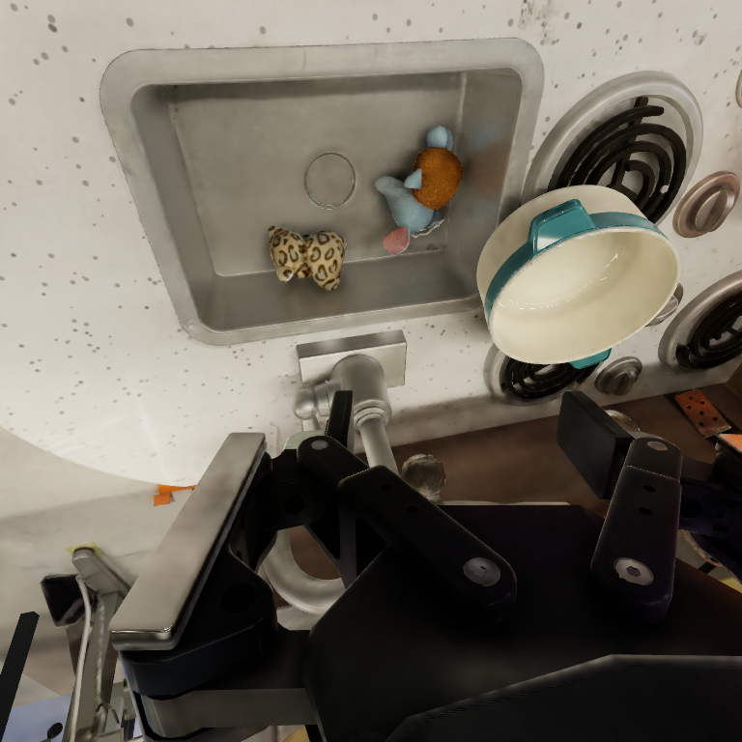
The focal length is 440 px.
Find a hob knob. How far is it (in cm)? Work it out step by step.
Location: (705, 216)
Edge pixels: (699, 199), (726, 217)
Size in the image = √((726 − 699)² + (217 − 199)²) = 32 px
True size ≈ 2.5 cm
Distance from the camera = focal length × true size ÷ size in the image = 440 × 2.5 ÷ 32 = 34.4 cm
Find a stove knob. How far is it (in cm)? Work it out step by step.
Location: (618, 387)
Edge pixels: (610, 393), (635, 368)
Size in the image = √((635 − 610)² + (393 − 368)²) = 35 px
True size ≈ 3.7 cm
Distance from the camera = focal length × true size ÷ size in the image = 440 × 3.7 ÷ 35 = 46.5 cm
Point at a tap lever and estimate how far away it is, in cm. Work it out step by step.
Location: (305, 407)
Edge pixels: (291, 411), (328, 405)
Size in the image = √((328 − 291)² + (411 − 405)²) = 37 px
True size ≈ 2.9 cm
Distance from the camera = focal length × true size ÷ size in the image = 440 × 2.9 ÷ 37 = 34.5 cm
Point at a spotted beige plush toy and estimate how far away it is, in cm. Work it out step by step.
Location: (287, 244)
Edge pixels: (270, 255), (342, 261)
Size in the image = √((342 − 270)² + (261 − 255)²) = 72 px
True size ≈ 5.8 cm
Distance from the camera = focal length × true size ÷ size in the image = 440 × 5.8 ÷ 72 = 35.4 cm
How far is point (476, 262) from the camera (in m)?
0.36
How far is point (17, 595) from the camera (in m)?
1.51
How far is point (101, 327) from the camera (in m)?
0.31
